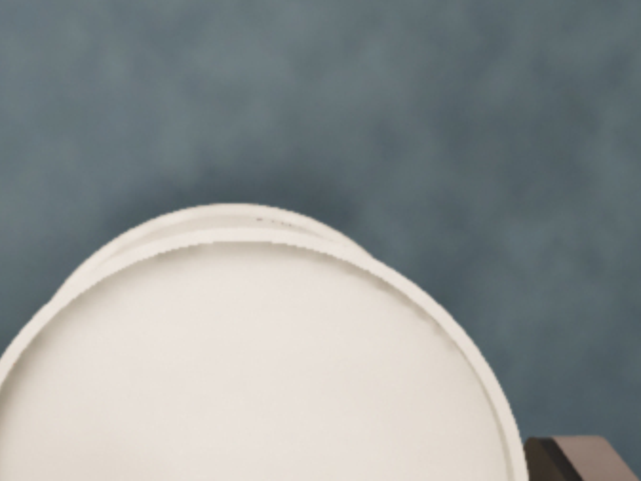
**When you look at this photo, can you tell me which of the two, the point at <162, 59> or the point at <335, 345>, is positioned farther away from the camera that took it? Format: JSON**
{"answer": "point at <162, 59>"}

**What's the camera depth reading for the point at <280, 35>, in centimeters? Format: JSON**
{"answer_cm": 19.1}

**Estimate the camera's range to the point at <577, 109>. Report lengths in centimeters. Format: JSON**
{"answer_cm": 19.6}

**How far does the camera sit from the point at <638, 94>, in centimeters? Format: JSON**
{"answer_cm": 19.7}

**Estimate how far from the lens the point at <345, 118> is. Report lengths in centimeters. Format: JSON**
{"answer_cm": 19.1}

**What distance is the point at <236, 130> from the camera at, in centimeters? Format: JSON**
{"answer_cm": 18.9}

**How long would a straight line from the point at <236, 130> to the point at <280, 35> be, in centimeters? Format: JSON**
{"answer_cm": 1.9}

